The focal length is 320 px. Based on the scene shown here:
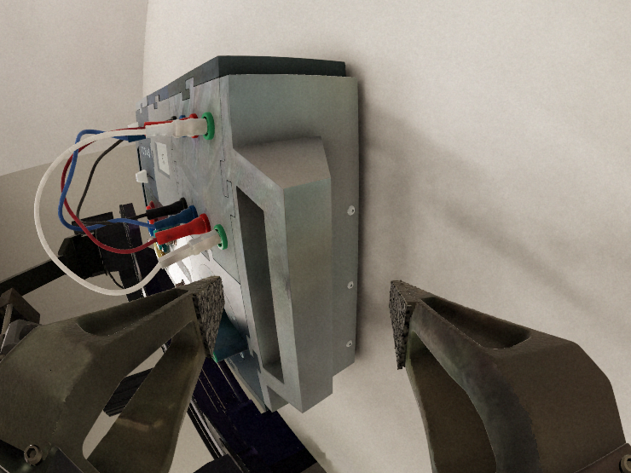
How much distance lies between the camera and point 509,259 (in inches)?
4.84

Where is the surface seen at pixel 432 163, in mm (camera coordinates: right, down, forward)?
(56, -34, 141)

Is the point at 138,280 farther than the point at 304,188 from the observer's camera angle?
Yes

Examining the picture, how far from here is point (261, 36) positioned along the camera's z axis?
0.721 ft

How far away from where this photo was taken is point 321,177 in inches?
4.38

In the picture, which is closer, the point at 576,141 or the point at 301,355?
the point at 576,141

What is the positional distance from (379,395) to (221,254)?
0.17 m

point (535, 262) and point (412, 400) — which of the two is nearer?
point (535, 262)

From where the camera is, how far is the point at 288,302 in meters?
0.12

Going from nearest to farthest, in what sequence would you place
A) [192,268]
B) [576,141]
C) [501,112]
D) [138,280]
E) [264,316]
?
[576,141], [501,112], [264,316], [192,268], [138,280]

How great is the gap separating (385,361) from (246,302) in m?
0.11

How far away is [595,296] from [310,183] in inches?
4.89

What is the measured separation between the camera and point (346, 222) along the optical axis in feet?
0.59

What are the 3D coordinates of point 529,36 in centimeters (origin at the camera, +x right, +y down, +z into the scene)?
(8.3, -7.5, 8.5)

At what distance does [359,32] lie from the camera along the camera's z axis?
0.15m

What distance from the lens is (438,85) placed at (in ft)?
0.41

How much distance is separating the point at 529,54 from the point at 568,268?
87mm

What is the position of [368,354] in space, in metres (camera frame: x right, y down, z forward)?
(0.039, 0.088, 0.224)

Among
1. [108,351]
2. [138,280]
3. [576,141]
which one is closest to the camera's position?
[108,351]

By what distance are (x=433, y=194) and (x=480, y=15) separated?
0.285ft

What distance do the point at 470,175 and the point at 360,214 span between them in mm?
77

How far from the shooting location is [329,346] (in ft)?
0.47

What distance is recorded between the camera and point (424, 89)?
13.2 cm
